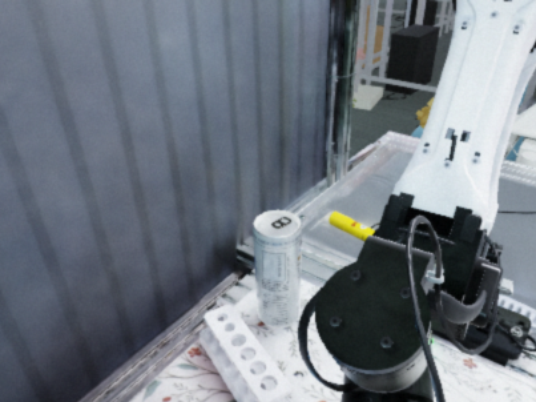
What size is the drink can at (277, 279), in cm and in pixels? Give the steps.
Physical size ≈ 15.2 cm
Edge pixels: (277, 210), (277, 328)
Apparent size = 328 - 210 = 118 px
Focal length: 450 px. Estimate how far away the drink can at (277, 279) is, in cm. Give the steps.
Depth = focal length * physical size / apparent size = 450 * 15.2 / 118 = 58.0 cm
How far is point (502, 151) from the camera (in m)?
0.422
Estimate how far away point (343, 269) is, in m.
0.239
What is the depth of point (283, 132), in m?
0.729
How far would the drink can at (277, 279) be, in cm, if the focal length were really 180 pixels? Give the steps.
Depth = focal length * physical size / apparent size = 180 * 15.2 / 118 = 23.2 cm
